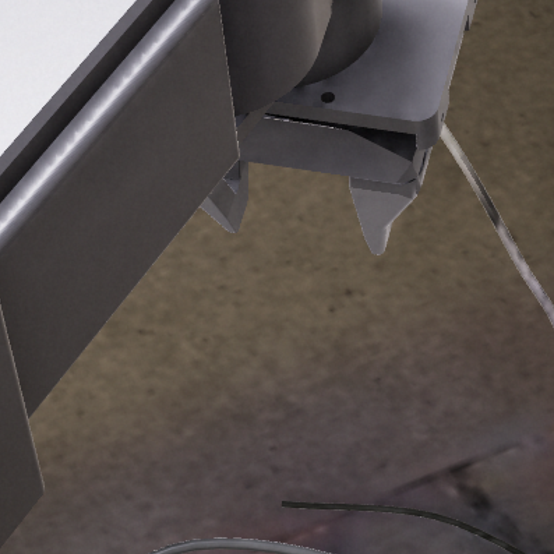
Query: The point at <106, 332> is how far from the camera (meters)? Number only.
Result: 2.27
Query: When you look at this photo, can you tell me which of the two, the point at <145, 463> or the point at <159, 112>, is positioned farther away from the camera that took it?
Result: point at <145, 463>
Query: So how far away from us is the point at <275, 175> in this picture (meters)? Number only.
Result: 2.41
Query: The point at <281, 529> is how far from the camera (meters)? Number only.
Result: 2.10
Query: From the camera, how far is the point at <250, 463> (meters)? Number only.
Result: 2.15
Query: What's the range from the camera to the point at <335, 429> (meters)? Number only.
Result: 2.18
Query: Between the point at <145, 463> and the point at <106, 332>, what's the distance (meters)? Number only.
Result: 0.16
